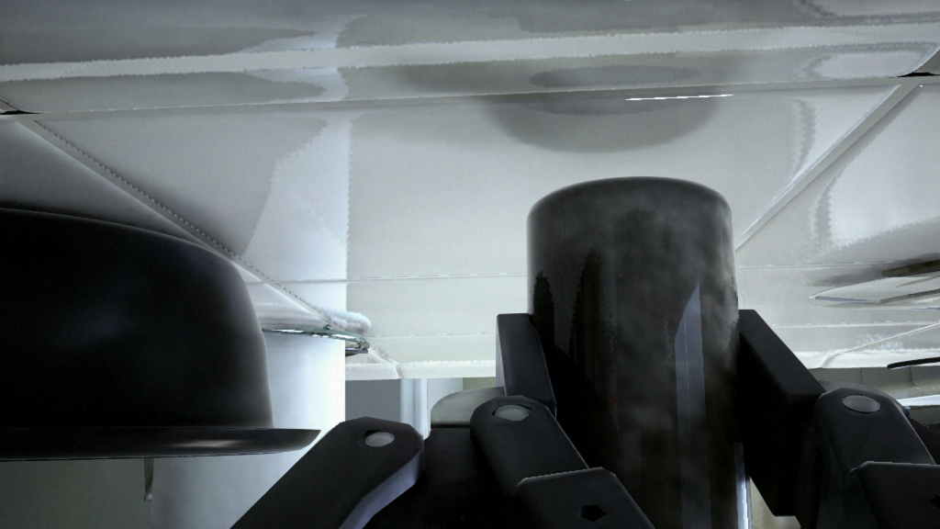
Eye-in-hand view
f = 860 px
Is the metal paper towel holder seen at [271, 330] leftward or rightward of the gripper?
Left
Please estimate how far the metal paper towel holder lies ahead of the gripper tips along its pointing axis.
About 19.8 centimeters
